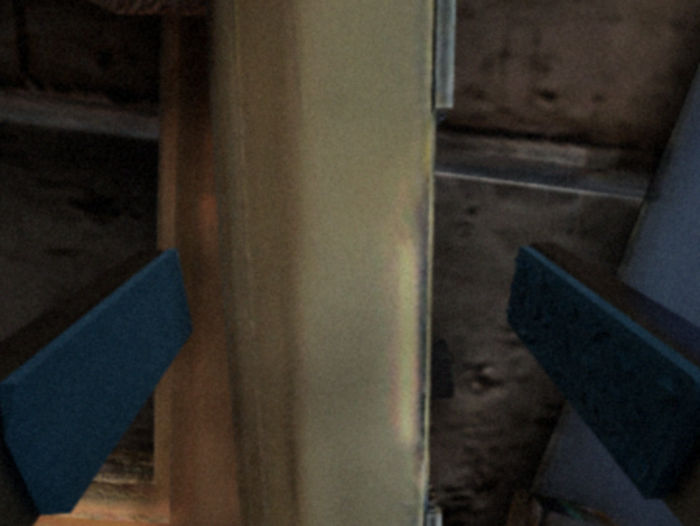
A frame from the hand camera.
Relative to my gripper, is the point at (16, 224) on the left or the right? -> left
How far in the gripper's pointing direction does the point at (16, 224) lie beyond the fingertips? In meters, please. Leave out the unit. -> 0.052
